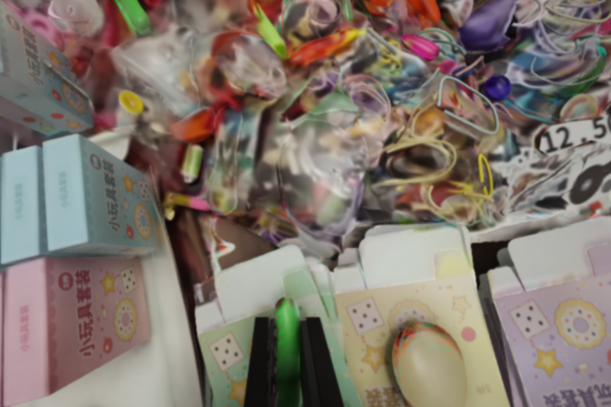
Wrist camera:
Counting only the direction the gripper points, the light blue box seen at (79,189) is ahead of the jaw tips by 3.6 cm.
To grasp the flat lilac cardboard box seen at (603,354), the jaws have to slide right.
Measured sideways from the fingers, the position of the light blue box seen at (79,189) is 11.3 cm to the left.
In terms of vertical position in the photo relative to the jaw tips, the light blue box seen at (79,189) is further up.
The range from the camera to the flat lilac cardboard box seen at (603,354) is 14.9 cm.
